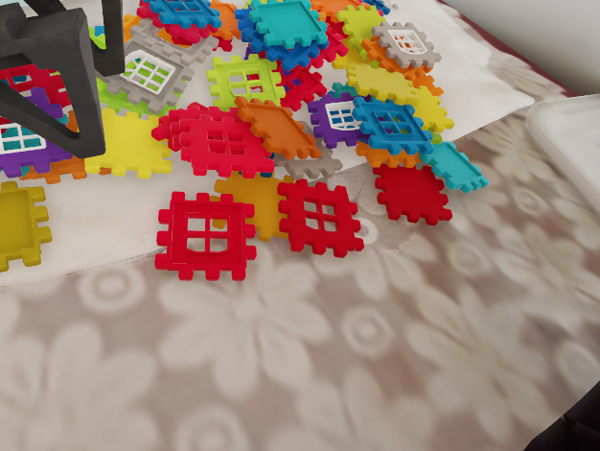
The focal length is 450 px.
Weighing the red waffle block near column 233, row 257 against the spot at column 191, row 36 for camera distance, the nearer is the red waffle block near column 233, row 257.
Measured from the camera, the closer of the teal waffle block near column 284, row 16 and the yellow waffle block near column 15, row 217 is the yellow waffle block.
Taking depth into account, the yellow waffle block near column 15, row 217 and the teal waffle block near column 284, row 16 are 242 millimetres apart.
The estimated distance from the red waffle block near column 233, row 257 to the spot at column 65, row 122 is 136 millimetres.
